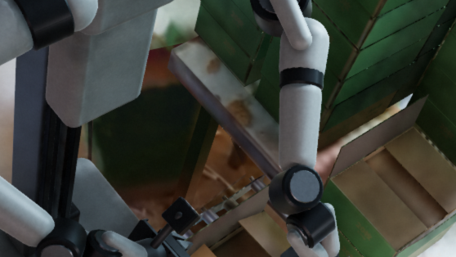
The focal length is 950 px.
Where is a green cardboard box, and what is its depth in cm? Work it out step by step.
Position in the image: (407, 182)
Edges: (368, 130), (440, 225)
Apparent span = √((440 - 368)² + (225 - 130)²) = 119 px
Physical span ≈ 21.9 cm
Depth = focal length · physical span / apparent span = 950 · 21.9 / 119 = 174.8 cm
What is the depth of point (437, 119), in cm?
204.8
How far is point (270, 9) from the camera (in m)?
1.367
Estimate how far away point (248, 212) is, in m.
1.634
